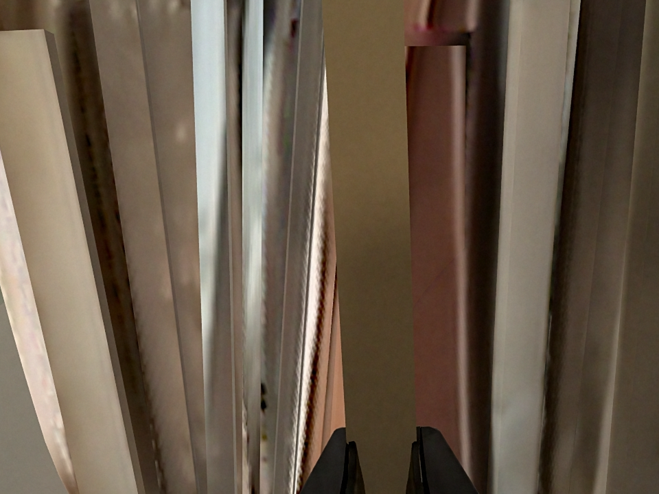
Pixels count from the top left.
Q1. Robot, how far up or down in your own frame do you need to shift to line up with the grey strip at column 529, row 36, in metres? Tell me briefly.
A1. 0.052 m up.

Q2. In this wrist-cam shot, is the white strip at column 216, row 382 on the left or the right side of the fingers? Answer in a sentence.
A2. I'm going with left.

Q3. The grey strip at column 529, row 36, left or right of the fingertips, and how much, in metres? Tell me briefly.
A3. Maybe 0.055 m right.

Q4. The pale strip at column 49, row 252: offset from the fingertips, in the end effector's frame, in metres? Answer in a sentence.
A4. Measured from the fingertips in the gripper's own frame, the pale strip at column 49, row 252 lies 0.109 m left, 0.011 m down and 0.098 m forward.

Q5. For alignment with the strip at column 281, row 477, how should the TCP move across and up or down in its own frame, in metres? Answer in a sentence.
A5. The offset is 0.036 m left and 0.112 m down.

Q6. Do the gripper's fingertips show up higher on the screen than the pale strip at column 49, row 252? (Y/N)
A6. N.

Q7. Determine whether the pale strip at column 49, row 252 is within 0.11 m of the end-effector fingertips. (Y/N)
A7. N

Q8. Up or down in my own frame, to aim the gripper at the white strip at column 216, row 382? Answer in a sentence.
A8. In the end effector's frame, pointing straight at the white strip at column 216, row 382 requires the gripper to move down.

